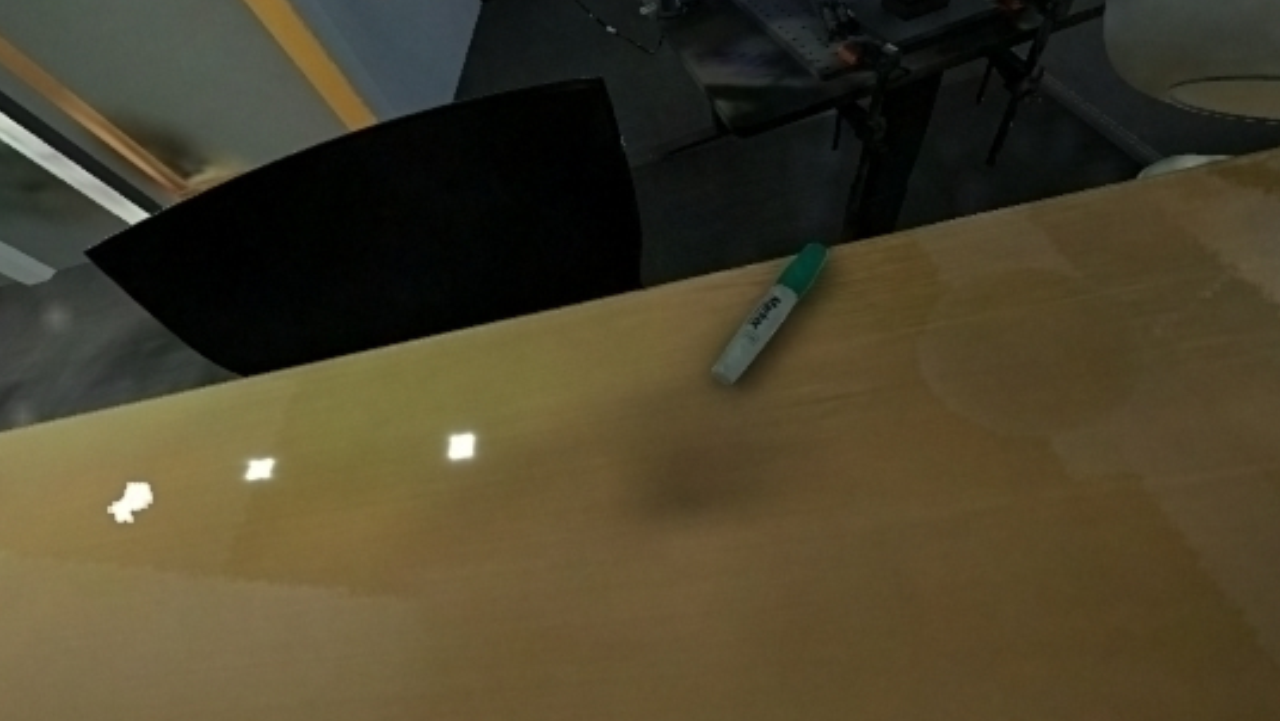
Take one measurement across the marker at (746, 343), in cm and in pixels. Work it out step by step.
Physical size: about 8.6 cm
Endpoints: (718, 381), (788, 289)
Size in the image = sqrt((788 - 718)^2 + (381 - 289)^2) = 116 px
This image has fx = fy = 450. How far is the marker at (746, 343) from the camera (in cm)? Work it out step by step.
Depth = focal length * physical size / size in the image = 450 * 8.6 / 116 = 33.4 cm
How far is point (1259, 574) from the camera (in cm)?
20.2
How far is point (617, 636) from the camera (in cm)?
24.6
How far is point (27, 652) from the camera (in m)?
0.32
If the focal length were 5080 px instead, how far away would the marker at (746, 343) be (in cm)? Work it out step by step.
Depth = focal length * physical size / size in the image = 5080 * 8.6 / 116 = 376.6 cm
